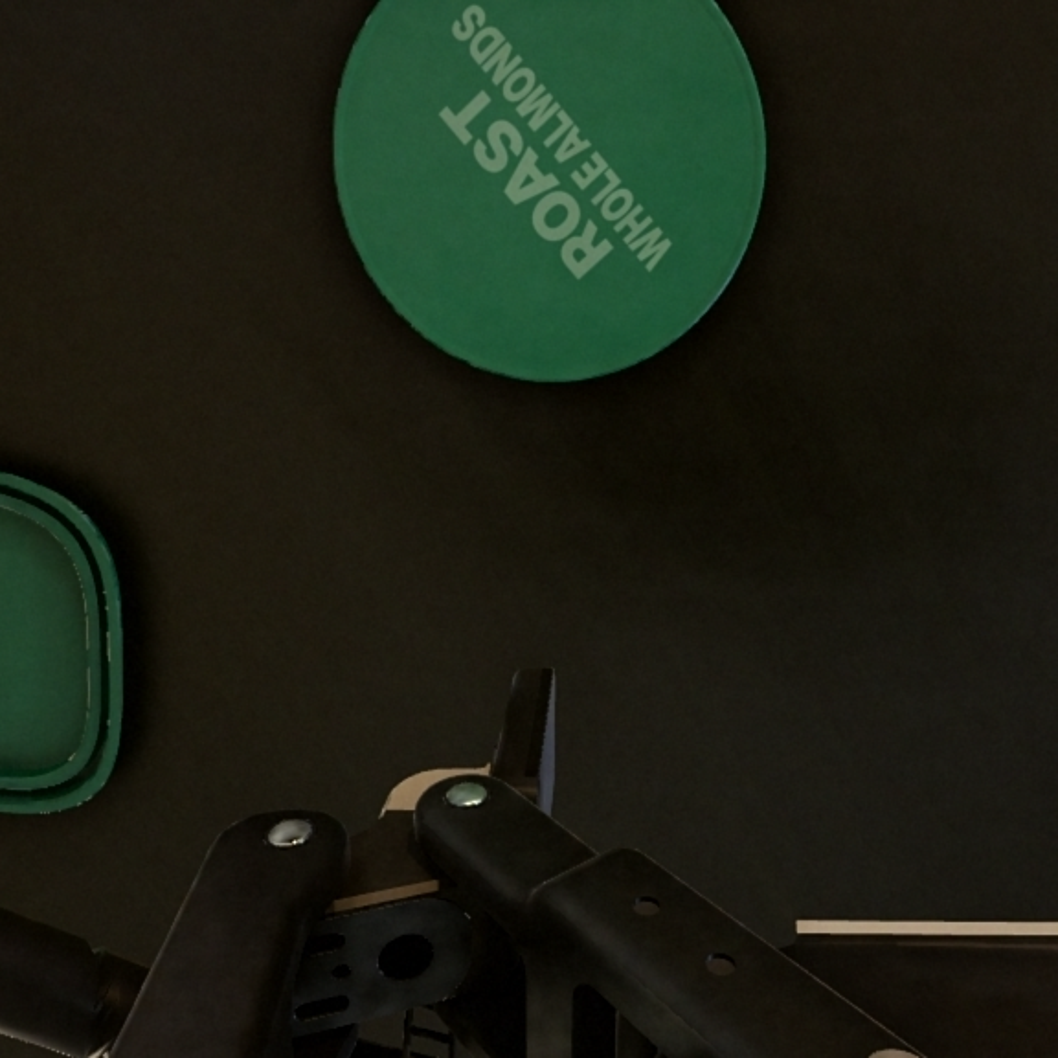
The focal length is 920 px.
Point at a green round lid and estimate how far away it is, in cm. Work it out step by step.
Location: (603, 131)
Edges: (336, 191), (761, 191)
Size in pixels = 761 - 336 = 425 px
Actual size ≈ 8.8 cm
Depth = focal length × actual size / size in pixels = 920 × 8.8 / 425 = 19.0 cm
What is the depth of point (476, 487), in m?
0.212
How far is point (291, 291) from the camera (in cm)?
20.1
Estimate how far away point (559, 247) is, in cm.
19.1
